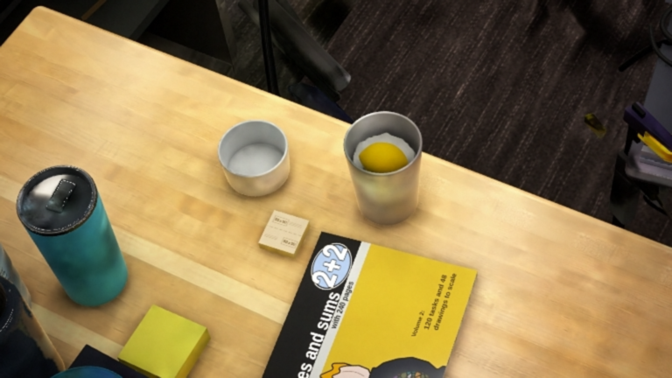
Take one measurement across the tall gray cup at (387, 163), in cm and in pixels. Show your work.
Real size ≈ 13.9 cm
Edges: (375, 112), (402, 221)
Size in the image = √((402 − 375)² + (221 − 112)²) = 112 px
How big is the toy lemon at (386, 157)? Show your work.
Real size ≈ 5.4 cm
Edges: (358, 157), (406, 157)
Size in the image = 406 − 358 = 48 px
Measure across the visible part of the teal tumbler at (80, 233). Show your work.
Real size ≈ 8.1 cm
Edges: (41, 253), (108, 219)
Size in the image = √((108 − 41)² + (253 − 219)²) = 75 px
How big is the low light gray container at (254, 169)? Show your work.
Real size ≈ 9.4 cm
Edges: (253, 120), (253, 195)
Size in the image = 195 − 120 = 75 px
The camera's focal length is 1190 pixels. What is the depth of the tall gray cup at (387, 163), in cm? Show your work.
Depth = focal length × real size / size in the image = 1190 × 13.9 / 112 = 147.7 cm
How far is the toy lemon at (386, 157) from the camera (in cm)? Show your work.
Depth = focal length × real size / size in the image = 1190 × 5.4 / 48 = 133.9 cm
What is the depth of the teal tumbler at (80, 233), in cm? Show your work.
Depth = focal length × real size / size in the image = 1190 × 8.1 / 75 = 128.5 cm
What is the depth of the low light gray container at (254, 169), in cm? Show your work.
Depth = focal length × real size / size in the image = 1190 × 9.4 / 75 = 149.1 cm
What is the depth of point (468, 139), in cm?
273.4
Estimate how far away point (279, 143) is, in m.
1.483
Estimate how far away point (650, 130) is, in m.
1.378
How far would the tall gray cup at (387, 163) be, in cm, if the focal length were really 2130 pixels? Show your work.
Depth = focal length × real size / size in the image = 2130 × 13.9 / 112 = 264.3 cm
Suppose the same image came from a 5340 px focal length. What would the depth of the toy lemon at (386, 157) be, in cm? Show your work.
Depth = focal length × real size / size in the image = 5340 × 5.4 / 48 = 600.8 cm
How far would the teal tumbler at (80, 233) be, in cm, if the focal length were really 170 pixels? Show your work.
Depth = focal length × real size / size in the image = 170 × 8.1 / 75 = 18.4 cm
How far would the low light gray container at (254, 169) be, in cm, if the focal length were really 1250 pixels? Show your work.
Depth = focal length × real size / size in the image = 1250 × 9.4 / 75 = 156.7 cm
